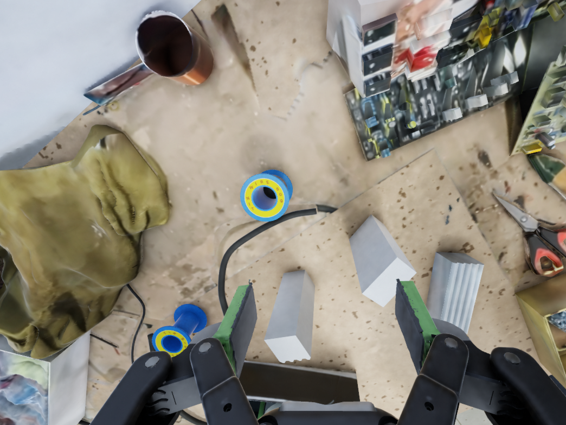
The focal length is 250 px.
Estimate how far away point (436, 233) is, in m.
0.301
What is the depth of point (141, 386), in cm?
8.5
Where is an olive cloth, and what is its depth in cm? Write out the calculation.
Position in the image: (71, 226)
Endpoints: (4, 169), (111, 313)
Size in the image = sqrt((111 - 4)^2 + (313 - 169)^2) = 179 px
Actual size ≈ 20.9 cm
Distance from the camera = focal length * actual size / size in the image = 250 * 20.9 / 179 = 29.2 cm
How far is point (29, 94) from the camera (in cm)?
22.3
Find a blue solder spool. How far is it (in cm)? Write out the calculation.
Position in the image: (250, 199)
Endpoints: (258, 173), (276, 219)
Size in the image = sqrt((276 - 258)^2 + (219 - 173)^2) = 49 px
Actual size ≈ 5.0 cm
Distance from the camera = focal length * actual size / size in the image = 250 * 5.0 / 49 = 25.5 cm
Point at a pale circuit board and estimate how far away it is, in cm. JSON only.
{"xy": [561, 100], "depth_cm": 21.7}
